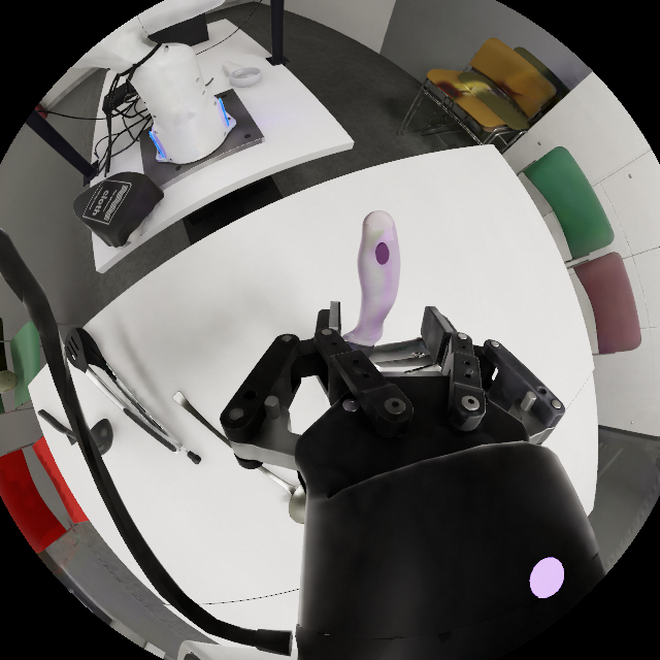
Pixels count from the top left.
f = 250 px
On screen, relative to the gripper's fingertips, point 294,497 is lower.
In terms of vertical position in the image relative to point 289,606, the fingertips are further up.
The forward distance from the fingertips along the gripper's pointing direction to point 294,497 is 0.028 metres.
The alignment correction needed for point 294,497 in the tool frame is 0.097 metres to the left and 0.364 metres down.
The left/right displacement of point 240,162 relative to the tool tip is 0.220 metres to the left.
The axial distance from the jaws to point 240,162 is 0.357 metres.
